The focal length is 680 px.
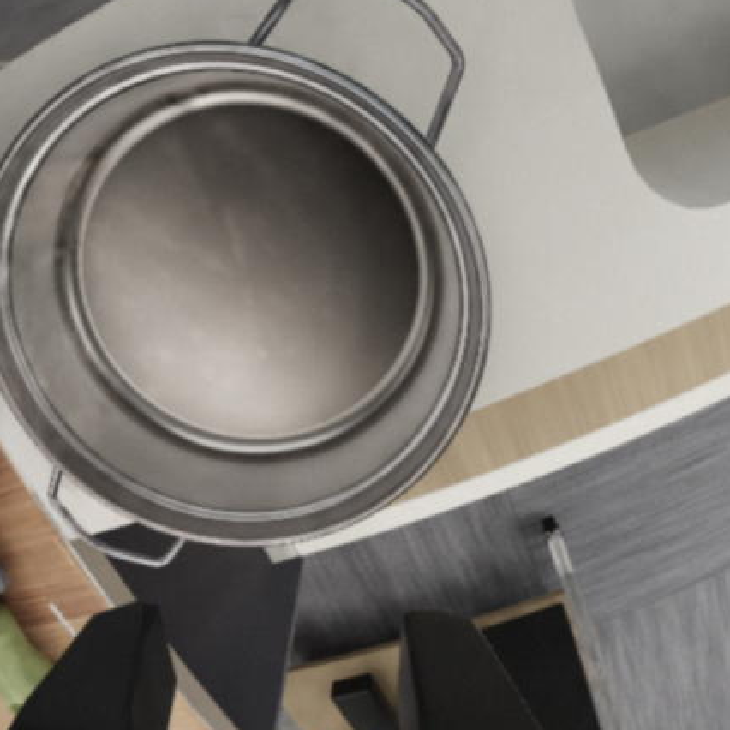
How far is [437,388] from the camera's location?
133mm

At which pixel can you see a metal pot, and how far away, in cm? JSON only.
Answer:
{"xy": [137, 319], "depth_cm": 15.0}

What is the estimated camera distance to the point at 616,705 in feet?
2.043

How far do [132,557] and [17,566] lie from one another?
0.220ft

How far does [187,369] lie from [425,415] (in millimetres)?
58

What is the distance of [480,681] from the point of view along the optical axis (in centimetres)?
9.3

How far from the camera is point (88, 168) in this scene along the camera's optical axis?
13.5 centimetres

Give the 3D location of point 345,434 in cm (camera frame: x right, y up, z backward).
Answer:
(-0.5, -1.6, -15.8)

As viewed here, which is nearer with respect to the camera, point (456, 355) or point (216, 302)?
point (456, 355)

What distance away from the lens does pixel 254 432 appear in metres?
0.161

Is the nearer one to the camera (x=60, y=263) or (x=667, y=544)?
(x=60, y=263)

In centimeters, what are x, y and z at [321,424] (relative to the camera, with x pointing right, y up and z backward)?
(-1.0, -1.4, -15.9)

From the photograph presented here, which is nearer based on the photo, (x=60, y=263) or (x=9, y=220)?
(x=9, y=220)

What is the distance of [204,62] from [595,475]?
84.9 centimetres

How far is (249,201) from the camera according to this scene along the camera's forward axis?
139 millimetres

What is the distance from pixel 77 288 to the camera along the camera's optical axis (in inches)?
5.79

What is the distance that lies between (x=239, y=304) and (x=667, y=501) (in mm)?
883

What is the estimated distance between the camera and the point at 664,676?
1023 mm
